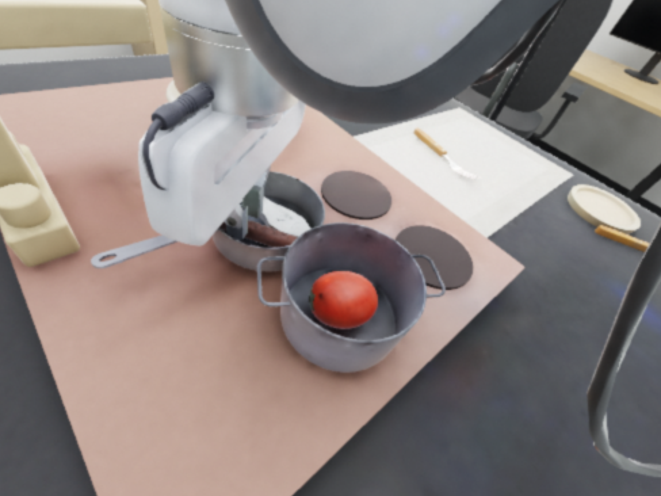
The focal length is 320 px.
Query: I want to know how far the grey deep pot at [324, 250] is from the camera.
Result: Around 31.6 centimeters
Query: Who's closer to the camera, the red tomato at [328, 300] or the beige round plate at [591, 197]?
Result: The red tomato
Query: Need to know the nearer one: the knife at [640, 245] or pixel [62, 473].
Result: Pixel [62, 473]
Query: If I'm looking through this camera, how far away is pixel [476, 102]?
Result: Around 186.7 centimeters
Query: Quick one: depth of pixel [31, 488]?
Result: Around 22.2 centimeters
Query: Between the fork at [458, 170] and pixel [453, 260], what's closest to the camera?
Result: Pixel [453, 260]
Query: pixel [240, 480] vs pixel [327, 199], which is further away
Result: Pixel [327, 199]
